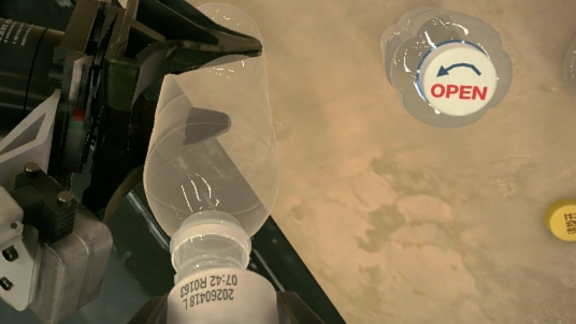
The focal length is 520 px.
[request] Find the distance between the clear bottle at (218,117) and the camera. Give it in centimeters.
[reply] 22.9 centimetres
